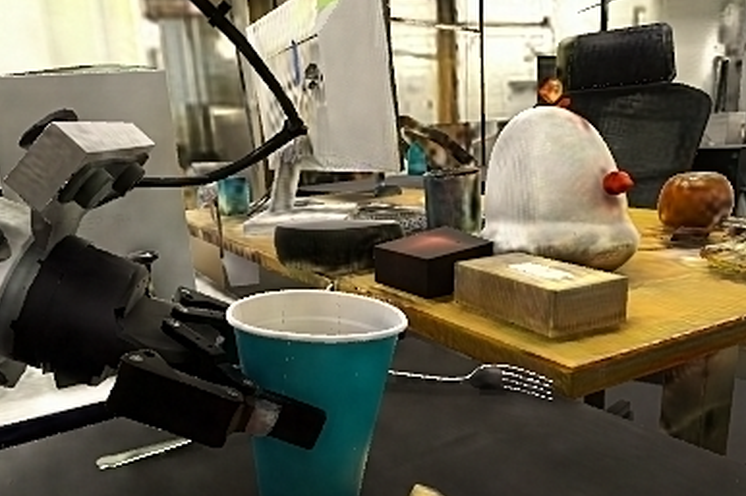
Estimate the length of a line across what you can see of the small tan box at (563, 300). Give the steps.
Actual span ≈ 17.9 cm
Edges: (454, 276), (625, 315)
Apparent span = sqrt((625 - 454)^2 + (315 - 276)^2) = 175 px
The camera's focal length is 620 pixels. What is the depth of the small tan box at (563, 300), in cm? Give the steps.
Depth = focal length * actual span / apparent span = 620 * 17.9 / 175 = 63.4 cm
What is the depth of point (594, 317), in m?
0.570
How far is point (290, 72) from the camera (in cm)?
135.2
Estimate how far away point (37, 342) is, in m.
0.313
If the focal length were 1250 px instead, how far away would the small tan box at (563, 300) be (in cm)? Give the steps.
Depth = focal length * actual span / apparent span = 1250 * 17.9 / 175 = 127.9 cm
